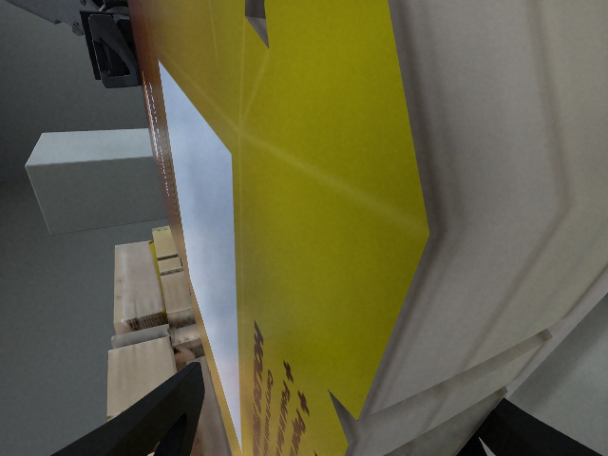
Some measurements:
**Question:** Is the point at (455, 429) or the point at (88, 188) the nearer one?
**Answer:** the point at (455, 429)

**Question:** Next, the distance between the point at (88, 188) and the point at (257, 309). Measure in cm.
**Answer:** 147.0 cm

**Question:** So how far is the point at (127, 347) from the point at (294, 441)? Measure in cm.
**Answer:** 24.5 cm

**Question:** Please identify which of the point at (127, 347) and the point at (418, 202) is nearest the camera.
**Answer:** the point at (418, 202)

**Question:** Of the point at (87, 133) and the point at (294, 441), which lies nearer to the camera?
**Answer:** the point at (294, 441)

